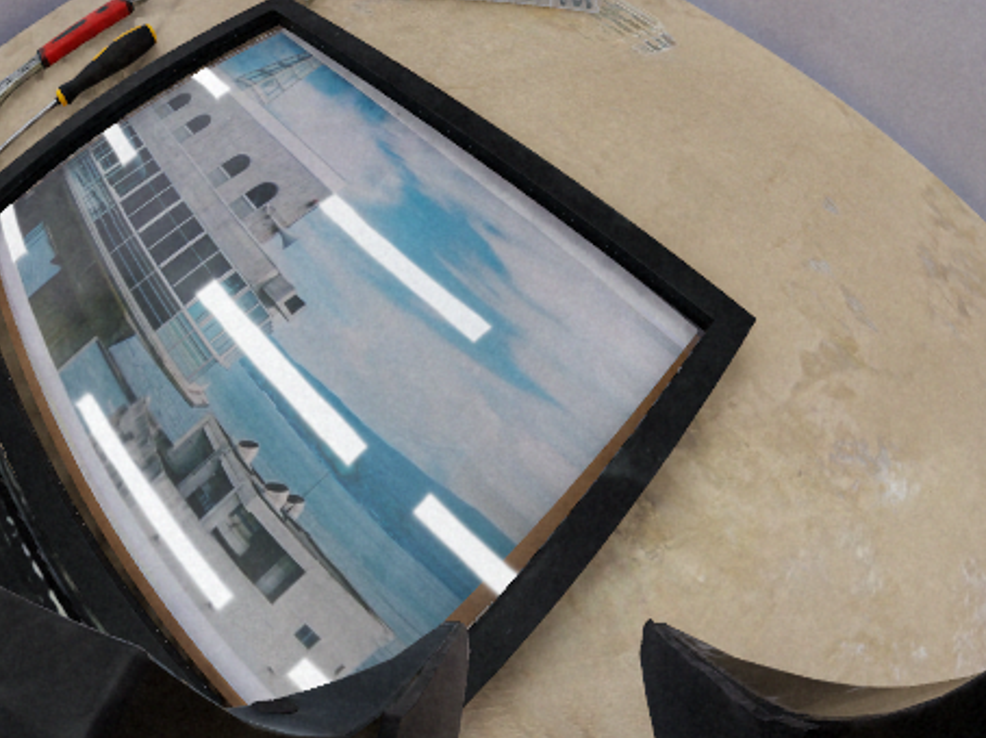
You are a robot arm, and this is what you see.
To point right at the spot at pixel x=211, y=44, I need to shift 24.9 centimeters left and 17.5 centimeters up.
To line the gripper up with the spot at pixel x=685, y=196 in its own frame, it must move 5.0 centimeters up.
To center on the spot at pixel x=713, y=424, the arm must translate right.
The left-right offset of the spot at pixel x=685, y=196 with respect to the end effector is 10.0 centimeters right.
Along where the gripper points, the separation between its tips and the spot at pixel x=685, y=196 is 28.5 centimeters.
